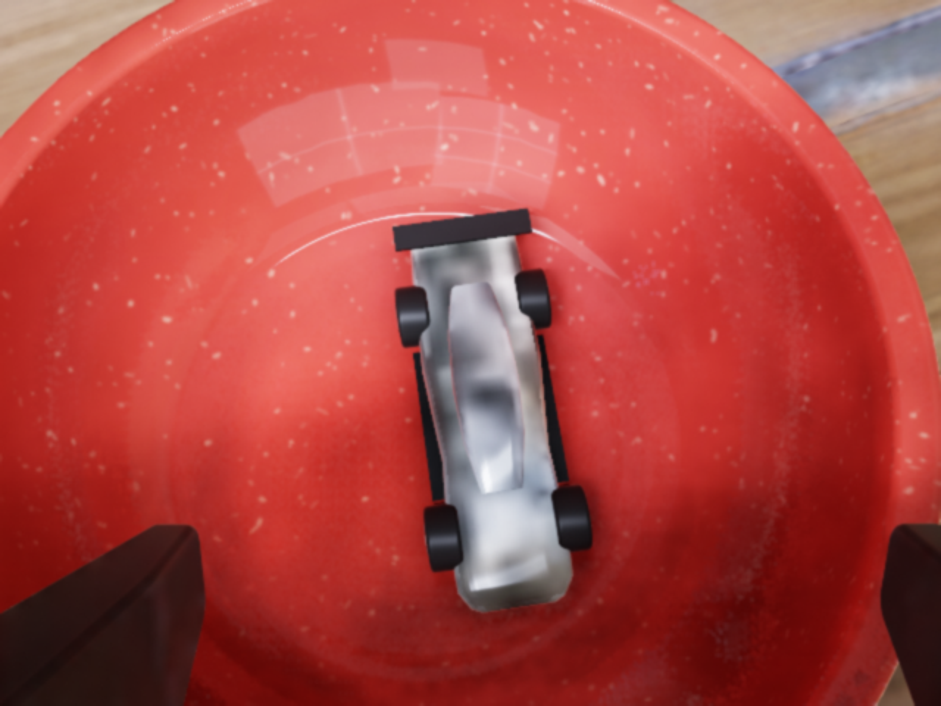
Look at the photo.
Measured from the fingertips, pixel (549, 619) is 9.5 centimetres away.
On the wrist cam picture, pixel (877, 249) is away from where the fingers aim, vertically, by 1.5 centimetres up.
Centering the tool tip on pixel (877, 249) calls for a sideways translation of 5.8 centimetres to the right.
Right now, pixel (425, 224) is 11.6 centimetres from the gripper tips.
